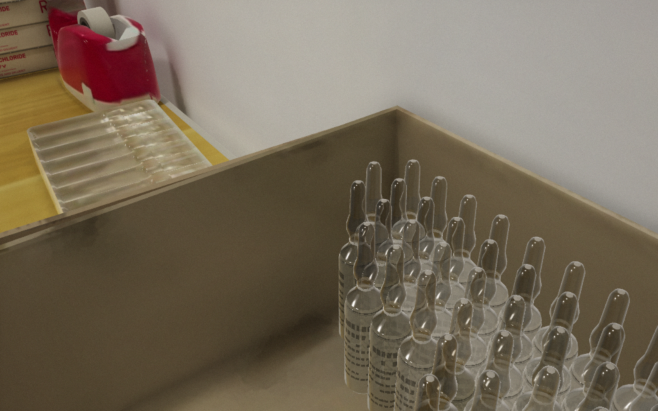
[request] Judging by depth only, is the spot at pixel (601, 284) nearer to the viewer than the spot at pixel (271, 295)?
[reply] yes
[request] Please compare the spot at pixel (472, 153) and the spot at pixel (648, 299) and say which is nearer to the camera.
[reply] the spot at pixel (648, 299)
[request] What depth does the camera see the spot at pixel (279, 221) at?
[reply] 29.3cm
[request] Please tell me the depth of the spot at pixel (134, 218) as seen from the camera.
[reply] 24.3cm
[request] Estimate how far from the lens the spot at pixel (204, 321) is.
[reply] 29.4cm
[request] How far does the spot at pixel (601, 284) sit from the spot at pixel (134, 218)?
[reply] 18.3cm
[request] I'd like to know the distance between the spot at pixel (204, 321) and the spot at pixel (472, 153).
[reply] 14.5cm
